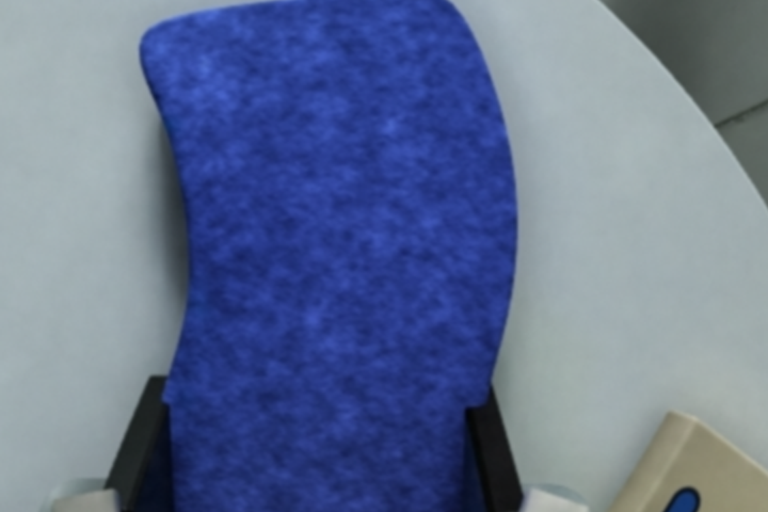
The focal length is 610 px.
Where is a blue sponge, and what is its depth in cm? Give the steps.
Pixel: (304, 384)
Edge pixels: (188, 278), (515, 257)
Size in the image = √((515 - 188)² + (278 - 257)²) = 328 px
Real size ≈ 6.1 cm
Depth = focal length × real size / size in the image = 610 × 6.1 / 328 = 11.3 cm
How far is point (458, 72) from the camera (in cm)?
10.8
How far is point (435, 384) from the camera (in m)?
0.111
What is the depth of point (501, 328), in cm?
11.1
